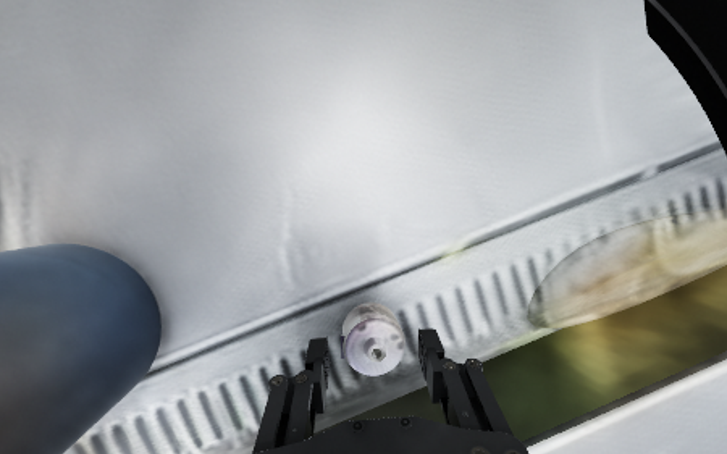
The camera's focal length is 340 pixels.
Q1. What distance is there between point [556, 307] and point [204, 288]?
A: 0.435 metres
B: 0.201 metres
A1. B

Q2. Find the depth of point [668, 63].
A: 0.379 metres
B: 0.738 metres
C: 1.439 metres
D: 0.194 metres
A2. D

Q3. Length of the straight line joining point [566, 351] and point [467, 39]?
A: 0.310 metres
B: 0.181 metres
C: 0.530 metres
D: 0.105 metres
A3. B

